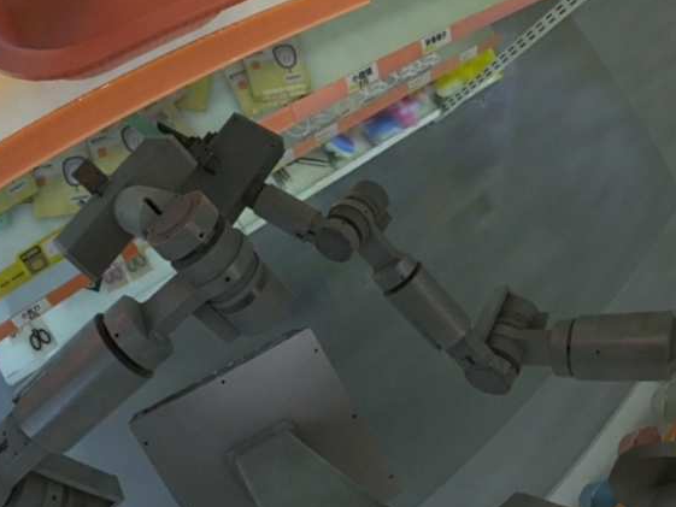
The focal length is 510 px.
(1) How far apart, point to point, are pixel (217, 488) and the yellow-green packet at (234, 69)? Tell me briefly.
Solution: Close to 954 mm.
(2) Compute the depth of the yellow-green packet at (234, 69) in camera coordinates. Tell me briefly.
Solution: About 811 mm from the camera.
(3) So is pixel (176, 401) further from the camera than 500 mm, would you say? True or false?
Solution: true
